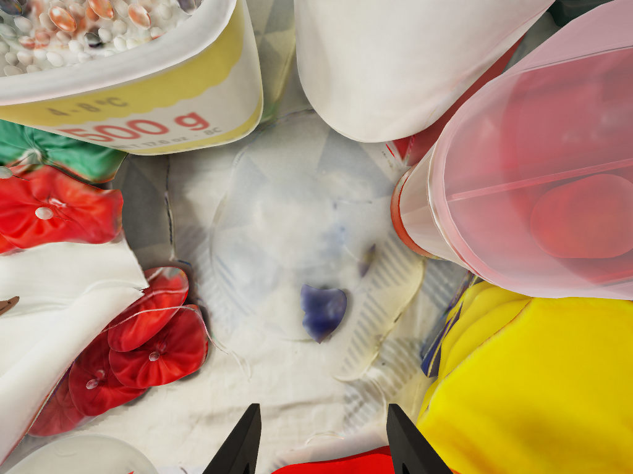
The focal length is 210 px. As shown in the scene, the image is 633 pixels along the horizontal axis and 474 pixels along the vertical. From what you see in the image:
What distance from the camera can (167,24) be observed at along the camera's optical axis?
0.10 m

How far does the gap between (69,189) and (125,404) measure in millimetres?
172

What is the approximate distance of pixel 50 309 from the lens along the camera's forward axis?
0.507 feet

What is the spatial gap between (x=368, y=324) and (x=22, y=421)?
0.25m

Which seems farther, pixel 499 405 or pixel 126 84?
pixel 499 405

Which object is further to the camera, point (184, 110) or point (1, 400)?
point (1, 400)

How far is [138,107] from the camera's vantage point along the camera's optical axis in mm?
84

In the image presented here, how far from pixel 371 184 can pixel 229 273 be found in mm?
130

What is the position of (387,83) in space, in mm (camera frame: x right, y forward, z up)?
(29, 85, 61)

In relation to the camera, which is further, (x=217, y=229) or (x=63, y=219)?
(x=217, y=229)

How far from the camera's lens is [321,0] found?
0.226 ft

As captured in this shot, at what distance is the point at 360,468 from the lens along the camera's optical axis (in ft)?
0.51

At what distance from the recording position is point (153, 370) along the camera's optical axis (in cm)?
15.7

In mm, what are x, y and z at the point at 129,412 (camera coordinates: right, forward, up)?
(-151, 171, -142)

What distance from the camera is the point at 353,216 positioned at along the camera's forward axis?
16.3 centimetres

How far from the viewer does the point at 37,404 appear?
0.475 ft

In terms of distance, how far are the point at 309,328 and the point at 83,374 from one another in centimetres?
17.3
